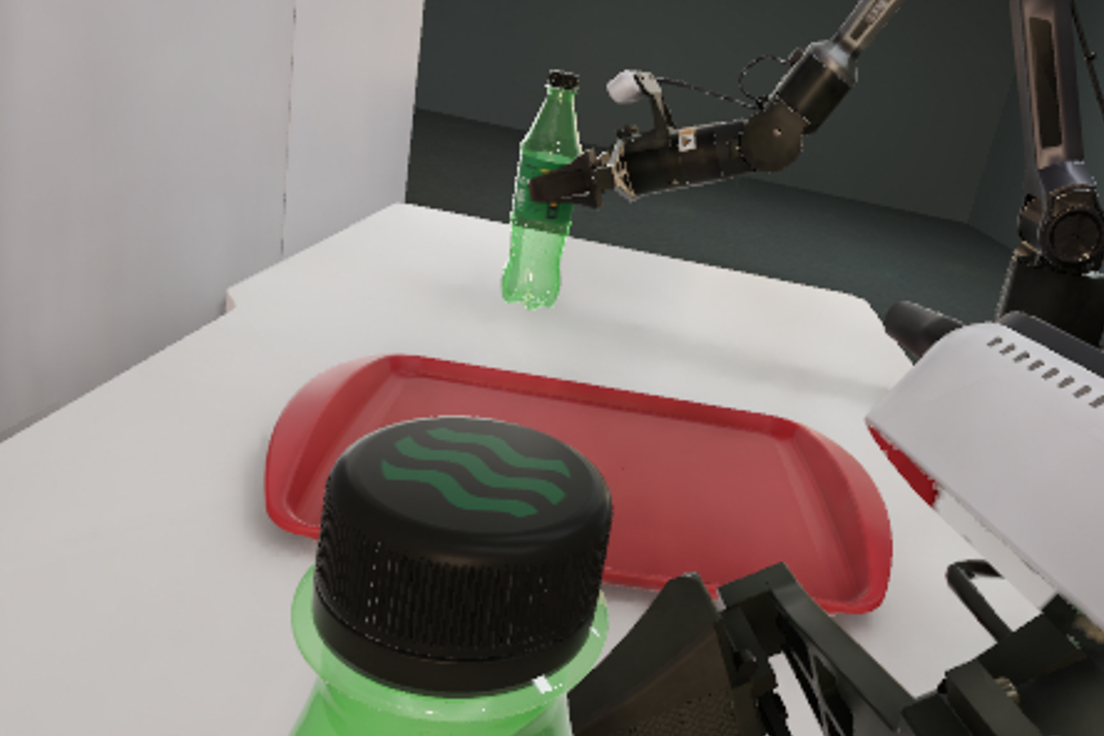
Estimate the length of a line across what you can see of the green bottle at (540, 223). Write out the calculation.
Real size ~ 22.2 cm
Edge pixels: (527, 308), (561, 90)
Size in pixels = sqrt((561 - 527)**2 + (308 - 90)**2) = 221 px
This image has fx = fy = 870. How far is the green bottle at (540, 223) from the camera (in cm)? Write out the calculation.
Depth = focal length * real size / size in pixels = 870 * 22.2 / 221 = 87.4 cm
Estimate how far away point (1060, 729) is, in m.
0.134
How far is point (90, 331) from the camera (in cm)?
60.8
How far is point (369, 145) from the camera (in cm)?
109.0
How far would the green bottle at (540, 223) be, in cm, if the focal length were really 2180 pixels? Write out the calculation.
Depth = focal length * real size / size in pixels = 2180 * 22.2 / 221 = 219.0 cm
